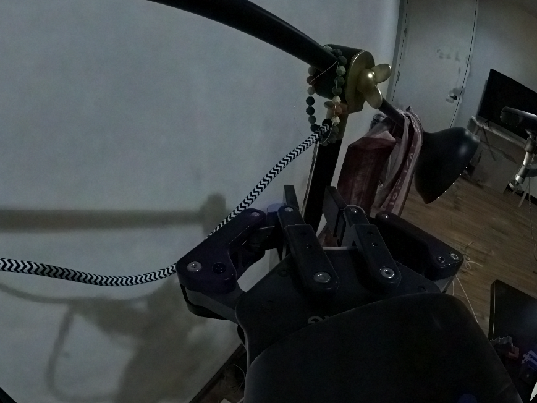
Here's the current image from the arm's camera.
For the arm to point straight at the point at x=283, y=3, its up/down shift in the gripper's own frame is 26.0 cm up.
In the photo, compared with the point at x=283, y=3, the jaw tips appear lower.
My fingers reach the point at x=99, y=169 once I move 21.0 cm left, 1.1 cm up and 3.9 cm forward.
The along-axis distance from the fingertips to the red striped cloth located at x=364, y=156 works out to 21.2 cm.
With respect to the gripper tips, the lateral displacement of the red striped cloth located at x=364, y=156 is 13.6 cm right.
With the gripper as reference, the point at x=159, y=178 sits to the left.
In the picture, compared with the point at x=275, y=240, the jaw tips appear higher.
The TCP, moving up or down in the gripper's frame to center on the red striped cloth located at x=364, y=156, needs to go 2.4 cm down.
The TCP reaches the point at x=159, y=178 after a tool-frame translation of 17.3 cm left, 2.7 cm down and 10.9 cm forward.
